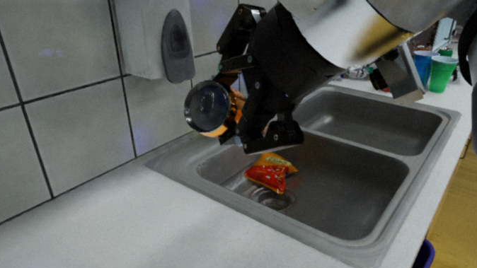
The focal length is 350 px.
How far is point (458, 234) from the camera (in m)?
1.900
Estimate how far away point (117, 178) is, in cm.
77.1
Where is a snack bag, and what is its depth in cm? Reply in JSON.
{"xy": [268, 169], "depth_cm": 99.0}
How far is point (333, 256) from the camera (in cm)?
57.6
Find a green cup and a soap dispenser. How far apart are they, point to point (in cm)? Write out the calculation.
Green cup: at (439, 76), depth ≈ 126.8 cm
Soap dispenser: at (170, 47), depth ≈ 69.6 cm
Difference across the image ≈ 83.9 cm
Depth difference = 126.8 - 69.6 = 57.2 cm
Distance = √(difference across the image² + depth difference²) = √(83.9² + 57.2²) = 101.5 cm
